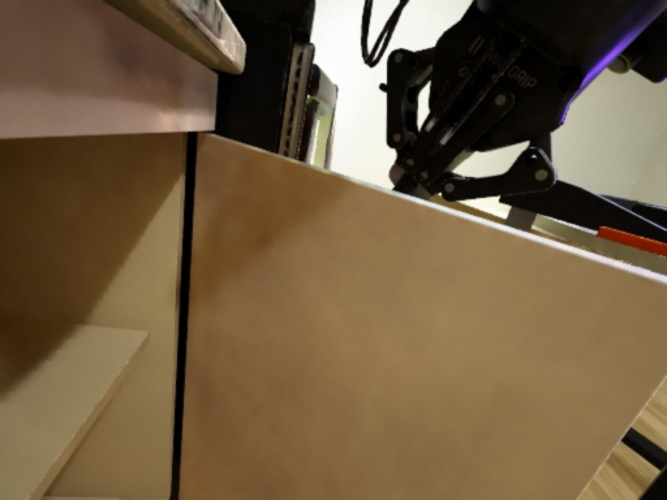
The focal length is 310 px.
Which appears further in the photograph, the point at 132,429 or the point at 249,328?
the point at 132,429

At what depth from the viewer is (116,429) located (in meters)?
0.466

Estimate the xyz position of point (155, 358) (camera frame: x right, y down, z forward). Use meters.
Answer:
(-0.243, 0.149, 0.429)

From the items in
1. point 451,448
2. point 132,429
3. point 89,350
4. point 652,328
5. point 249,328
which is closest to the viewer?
point 652,328

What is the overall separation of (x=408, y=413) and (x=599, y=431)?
0.103m

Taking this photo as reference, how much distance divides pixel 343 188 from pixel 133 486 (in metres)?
0.616

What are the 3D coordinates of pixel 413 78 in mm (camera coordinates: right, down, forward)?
(50, -107, 196)

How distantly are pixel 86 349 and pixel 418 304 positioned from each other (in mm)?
386

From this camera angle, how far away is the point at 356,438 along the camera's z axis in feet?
0.821

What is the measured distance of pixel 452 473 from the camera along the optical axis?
0.199 metres

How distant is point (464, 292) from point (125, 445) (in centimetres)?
56.6

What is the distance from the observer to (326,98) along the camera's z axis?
425mm

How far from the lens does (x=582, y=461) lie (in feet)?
0.502

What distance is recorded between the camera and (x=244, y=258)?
0.316m

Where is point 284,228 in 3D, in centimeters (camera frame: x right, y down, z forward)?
(-4.2, -1.9, 27.1)

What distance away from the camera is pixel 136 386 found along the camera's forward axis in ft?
1.450

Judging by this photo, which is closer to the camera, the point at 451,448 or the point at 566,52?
the point at 566,52

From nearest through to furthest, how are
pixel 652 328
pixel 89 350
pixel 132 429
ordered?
pixel 652 328
pixel 89 350
pixel 132 429

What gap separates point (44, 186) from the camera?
1.105ft

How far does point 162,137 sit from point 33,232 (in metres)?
0.187

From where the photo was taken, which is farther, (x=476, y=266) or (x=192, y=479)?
(x=192, y=479)

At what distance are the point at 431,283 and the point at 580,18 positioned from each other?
5.42 inches

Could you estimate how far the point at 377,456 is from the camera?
0.239m
